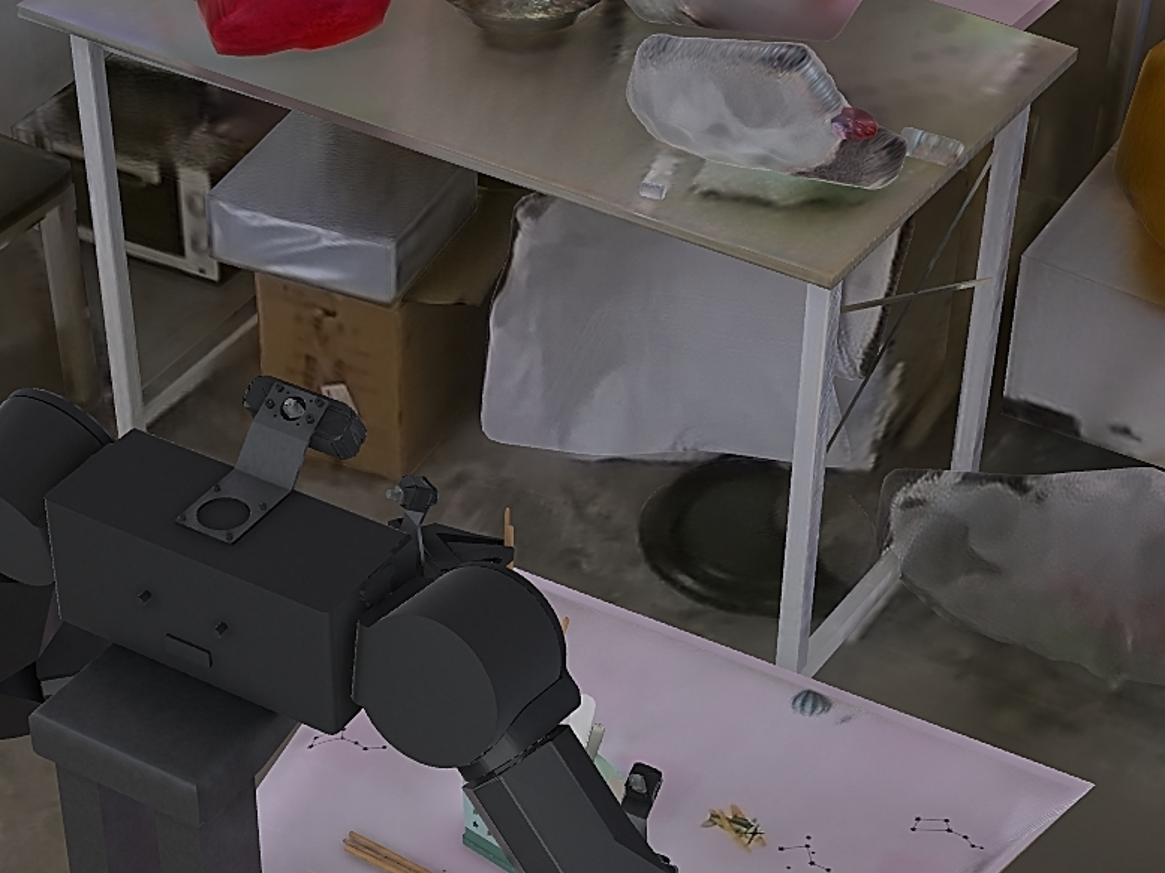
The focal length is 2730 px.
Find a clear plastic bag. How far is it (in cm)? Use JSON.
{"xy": [975, 560], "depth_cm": 369.2}
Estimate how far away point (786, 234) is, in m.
3.183
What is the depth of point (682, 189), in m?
3.265
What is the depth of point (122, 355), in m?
4.013
